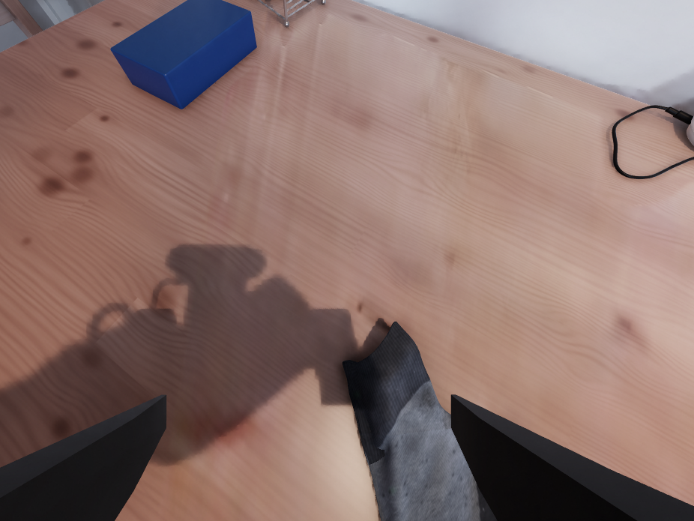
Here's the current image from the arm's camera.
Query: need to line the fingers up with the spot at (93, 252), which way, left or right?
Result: Left.
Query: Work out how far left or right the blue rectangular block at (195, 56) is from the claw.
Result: 5.3 inches to the left.
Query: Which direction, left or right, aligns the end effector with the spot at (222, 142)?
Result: Left.
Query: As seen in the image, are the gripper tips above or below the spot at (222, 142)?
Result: Below.
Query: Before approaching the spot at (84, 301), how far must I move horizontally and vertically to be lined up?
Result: 7.6 inches to the left, then 0.0 inches up.
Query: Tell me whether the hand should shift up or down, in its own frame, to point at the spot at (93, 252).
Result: Up.
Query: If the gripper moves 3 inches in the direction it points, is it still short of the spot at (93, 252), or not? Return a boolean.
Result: True
